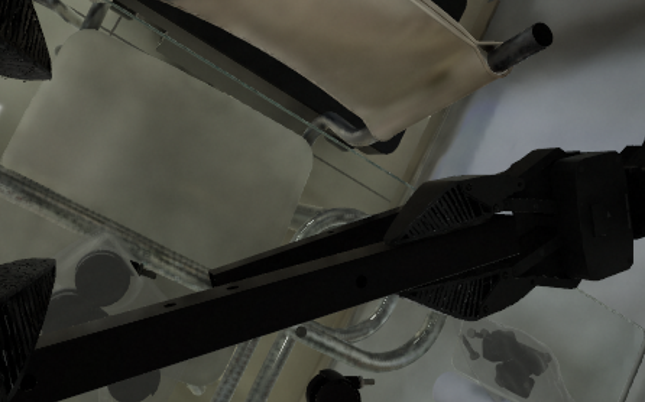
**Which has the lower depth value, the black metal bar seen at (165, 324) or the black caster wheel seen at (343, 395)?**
the black metal bar

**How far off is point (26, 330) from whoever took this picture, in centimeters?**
roughly 15.4 centimeters

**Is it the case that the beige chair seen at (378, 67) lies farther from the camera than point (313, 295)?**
yep

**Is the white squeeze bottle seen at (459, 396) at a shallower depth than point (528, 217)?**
nope

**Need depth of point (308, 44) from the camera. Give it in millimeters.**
roughly 600 millimeters

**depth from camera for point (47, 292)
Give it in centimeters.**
roughly 17.2 centimeters

